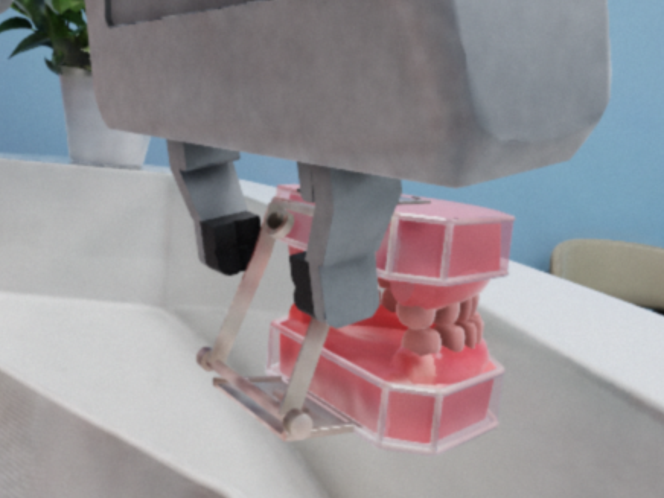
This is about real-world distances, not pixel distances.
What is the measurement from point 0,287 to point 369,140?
1028mm

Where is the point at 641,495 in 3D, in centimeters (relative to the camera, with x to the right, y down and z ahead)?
(10.1, 8.1, 29.9)

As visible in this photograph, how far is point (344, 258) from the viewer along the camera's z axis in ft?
0.66

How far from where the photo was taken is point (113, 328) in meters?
0.98

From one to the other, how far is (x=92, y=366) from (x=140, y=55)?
0.64 meters

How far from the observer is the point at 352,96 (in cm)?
15.6

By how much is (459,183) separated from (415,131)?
1.2 cm

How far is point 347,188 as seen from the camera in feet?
0.61

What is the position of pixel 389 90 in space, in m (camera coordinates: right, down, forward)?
(0.010, -0.030, 0.147)

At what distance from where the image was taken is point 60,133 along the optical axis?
6.569ft

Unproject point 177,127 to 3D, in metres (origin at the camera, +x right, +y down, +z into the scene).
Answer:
(-0.047, -0.038, 0.230)

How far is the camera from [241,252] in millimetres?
256

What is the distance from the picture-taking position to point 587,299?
0.48 metres

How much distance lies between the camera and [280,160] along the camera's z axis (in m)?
2.17

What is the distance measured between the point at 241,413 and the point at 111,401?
12.5cm

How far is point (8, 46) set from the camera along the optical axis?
1.92 metres
